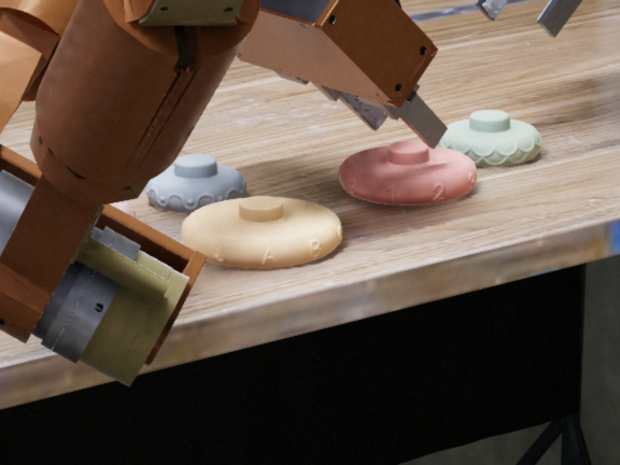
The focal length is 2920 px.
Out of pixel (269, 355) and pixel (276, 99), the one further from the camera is pixel (269, 355).
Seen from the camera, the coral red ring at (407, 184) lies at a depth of 5.8 ft.
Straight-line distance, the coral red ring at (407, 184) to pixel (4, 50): 1.3 ft.
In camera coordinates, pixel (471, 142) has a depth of 6.1 ft.
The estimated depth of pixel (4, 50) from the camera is 4.7 ft.
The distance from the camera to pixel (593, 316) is 9.3 ft.
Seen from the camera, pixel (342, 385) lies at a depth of 8.7 ft.
